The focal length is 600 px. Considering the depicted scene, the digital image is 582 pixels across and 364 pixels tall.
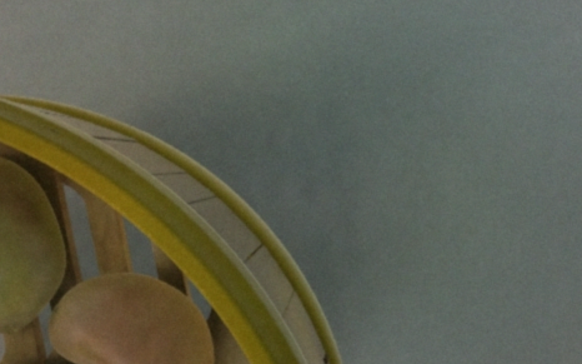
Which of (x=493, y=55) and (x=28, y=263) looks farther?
(x=493, y=55)

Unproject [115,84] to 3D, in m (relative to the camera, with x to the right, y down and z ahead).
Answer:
(-0.077, -0.043, 0.266)

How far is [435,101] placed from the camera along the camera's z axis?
0.257m

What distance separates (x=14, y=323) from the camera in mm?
156

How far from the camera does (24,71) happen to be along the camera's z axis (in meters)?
0.268

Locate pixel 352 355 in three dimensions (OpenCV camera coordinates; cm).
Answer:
(2.8, 7.7, 26.5)

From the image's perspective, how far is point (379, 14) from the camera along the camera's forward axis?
257 millimetres

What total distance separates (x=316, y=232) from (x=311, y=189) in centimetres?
1.9

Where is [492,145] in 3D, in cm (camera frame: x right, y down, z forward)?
(8.7, -1.6, 25.6)

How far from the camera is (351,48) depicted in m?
0.258

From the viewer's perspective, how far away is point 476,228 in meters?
0.259

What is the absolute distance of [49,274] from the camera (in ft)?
0.487

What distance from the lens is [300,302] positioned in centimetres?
16.4

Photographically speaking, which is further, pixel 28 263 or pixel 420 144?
pixel 420 144

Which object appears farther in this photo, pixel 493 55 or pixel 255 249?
pixel 493 55

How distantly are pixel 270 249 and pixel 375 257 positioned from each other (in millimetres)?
107

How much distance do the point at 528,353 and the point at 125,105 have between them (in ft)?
0.683

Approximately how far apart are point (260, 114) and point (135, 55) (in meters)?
0.060

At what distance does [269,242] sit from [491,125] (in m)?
0.135

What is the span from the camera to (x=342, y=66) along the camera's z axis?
0.259 meters

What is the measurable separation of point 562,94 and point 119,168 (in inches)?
7.99
